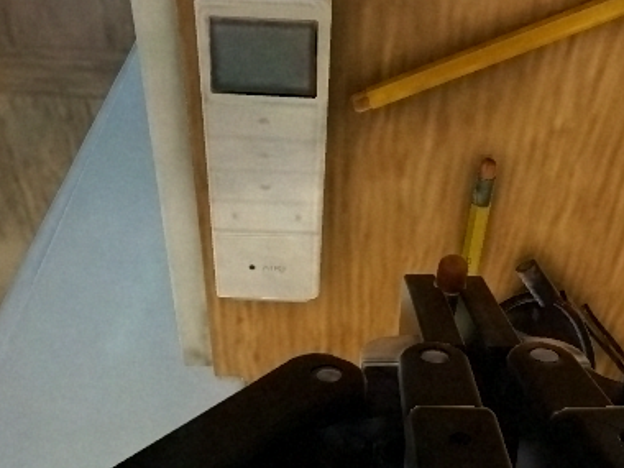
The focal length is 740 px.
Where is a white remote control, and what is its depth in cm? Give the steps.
Pixel: (276, 76)
Edges: (205, 139), (324, 143)
Apparent size = sqrt((324 - 205)**2 + (143 - 139)**2) = 119 px
Real size ~ 4.2 cm
Depth = focal length * real size / apparent size = 740 * 4.2 / 119 = 26.1 cm
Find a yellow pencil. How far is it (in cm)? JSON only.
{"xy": [504, 45], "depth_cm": 24.9}
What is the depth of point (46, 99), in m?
1.088
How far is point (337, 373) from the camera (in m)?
0.117
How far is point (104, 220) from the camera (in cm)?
46.3
